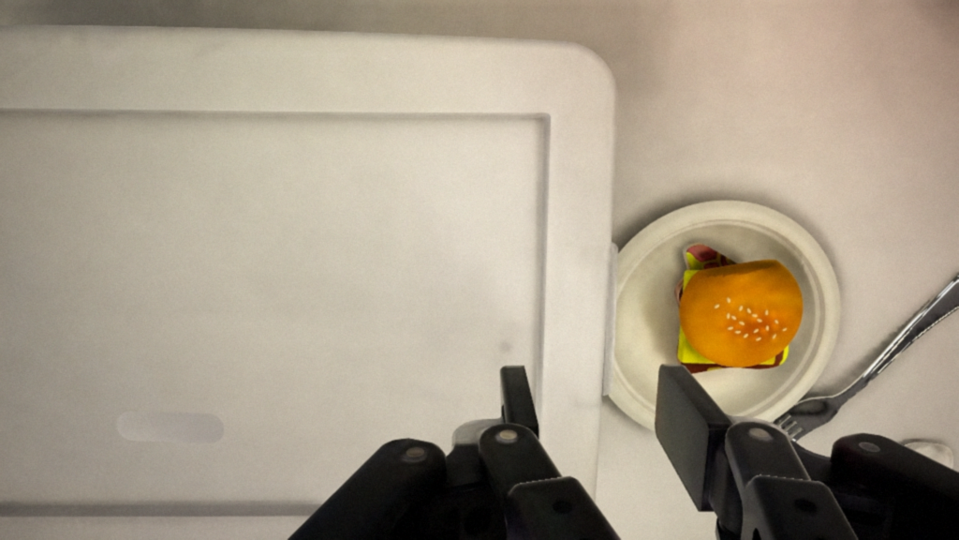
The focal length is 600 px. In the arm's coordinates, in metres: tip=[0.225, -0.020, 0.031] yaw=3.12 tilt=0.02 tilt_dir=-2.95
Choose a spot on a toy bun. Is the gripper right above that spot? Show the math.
Toy bun: pixel (751, 312)
Where the gripper would land: (560, 331)
Error right in the image ~ 0.124 m
Error up in the image ~ -0.027 m, ignoring height (the point only appears above the landing spot because of the viewpoint)
Image right, in the arm's axes = (cos(yaw), sin(yaw)) = (cos(3.12), sin(3.12)) = (-1.000, 0.022)
Image up, in the arm's axes = (-sin(yaw), cos(yaw)) = (-0.022, -1.000)
Move = error right * image right + error up * image up = 0.124 * (-1.000, 0.022) + (-0.027) * (-0.022, -1.000) = (-0.123, 0.030) m
Goal = tip + move = (0.225, -0.020) + (-0.123, 0.030) = (0.102, 0.010) m
Distance to move = sqrt((-0.123)**2 + 0.030**2) = 0.127 m
Lined up (within 0.02 m)? 0.127 >= 0.02, so no
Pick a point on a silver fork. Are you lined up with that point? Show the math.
Silver fork: pixel (924, 320)
Where the gripper would land: (560, 331)
Error right in the image ~ 0.255 m
Error up in the image ~ -0.046 m
Image right, in the arm's axes = (cos(yaw), sin(yaw)) = (cos(3.12), sin(3.12)) = (-1.000, 0.022)
Image up, in the arm's axes = (-sin(yaw), cos(yaw)) = (-0.022, -1.000)
Move = error right * image right + error up * image up = 0.255 * (-1.000, 0.022) + (-0.046) * (-0.022, -1.000) = (-0.254, 0.052) m
Goal = tip + move = (0.225, -0.020) + (-0.254, 0.052) = (-0.029, 0.032) m
Distance to move = sqrt((-0.254)**2 + 0.052**2) = 0.259 m
Lined up (within 0.02 m)? 0.259 >= 0.02, so no
